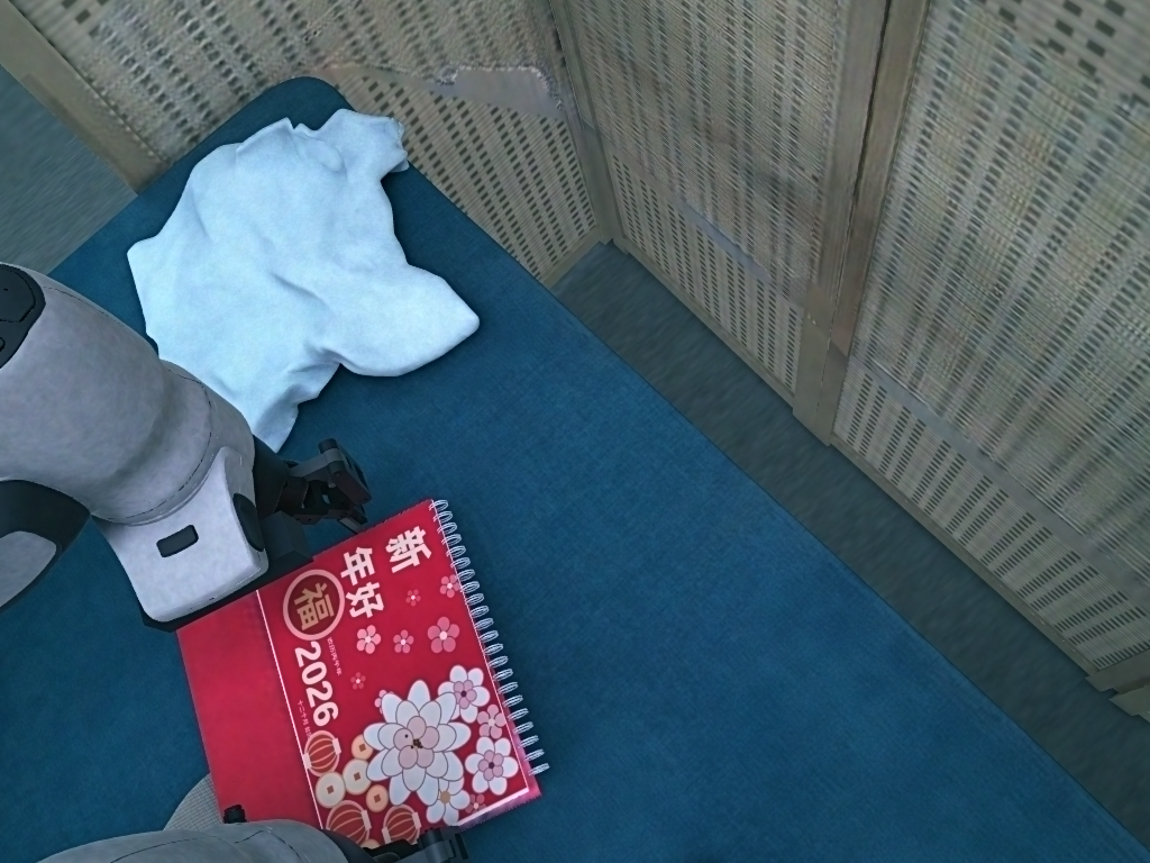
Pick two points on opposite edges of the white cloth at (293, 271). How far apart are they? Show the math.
Real size ~ 23.4 cm
Edges: (158, 352), (392, 214)
Size in the image = sqrt((392 - 158)**2 + (352 - 214)**2) = 272 px
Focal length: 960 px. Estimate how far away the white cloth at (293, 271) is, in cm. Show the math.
Depth = focal length * real size / size in the image = 960 * 23.4 / 272 = 82.6 cm
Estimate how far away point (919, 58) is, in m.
0.693
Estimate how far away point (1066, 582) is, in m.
1.126
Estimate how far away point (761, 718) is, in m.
0.665
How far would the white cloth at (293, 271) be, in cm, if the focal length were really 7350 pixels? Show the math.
Depth = focal length * real size / size in the image = 7350 * 23.4 / 272 = 632.3 cm
